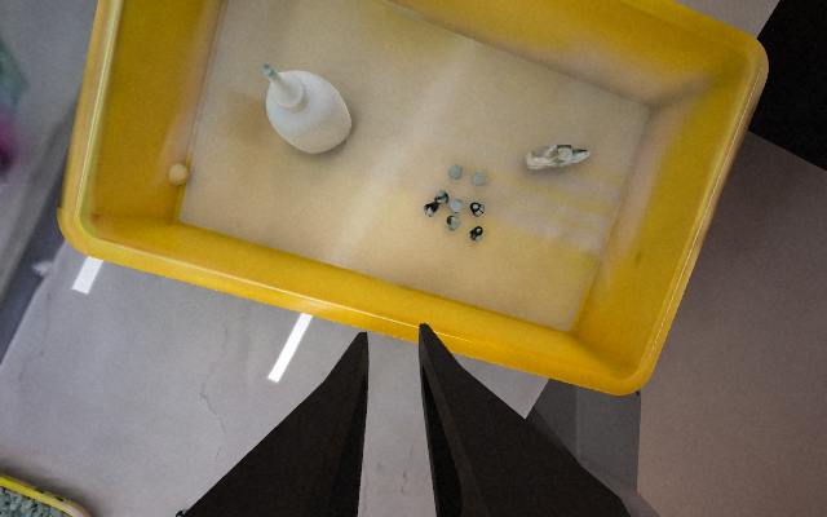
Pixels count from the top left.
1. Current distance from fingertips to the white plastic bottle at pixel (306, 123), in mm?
134 millimeters
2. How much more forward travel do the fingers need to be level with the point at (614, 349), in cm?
6.6 centimeters
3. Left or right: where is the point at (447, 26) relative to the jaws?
right
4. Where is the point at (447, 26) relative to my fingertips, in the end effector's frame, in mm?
right 47 millimeters / up 125 millimeters / forward 195 millimeters
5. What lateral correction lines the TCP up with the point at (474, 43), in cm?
right 6.8 centimeters
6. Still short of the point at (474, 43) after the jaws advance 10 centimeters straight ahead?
yes
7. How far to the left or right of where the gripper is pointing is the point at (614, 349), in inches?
right 6.4 inches
